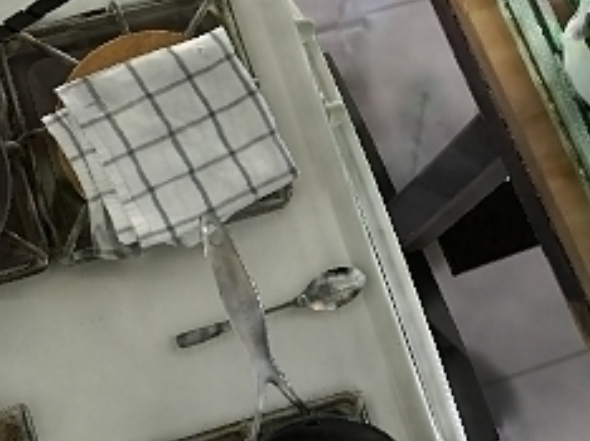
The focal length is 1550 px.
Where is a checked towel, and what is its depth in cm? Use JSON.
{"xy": [132, 157], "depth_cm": 130.3}
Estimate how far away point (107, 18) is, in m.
1.404
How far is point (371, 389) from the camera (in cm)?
134.1
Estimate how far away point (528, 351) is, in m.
2.337
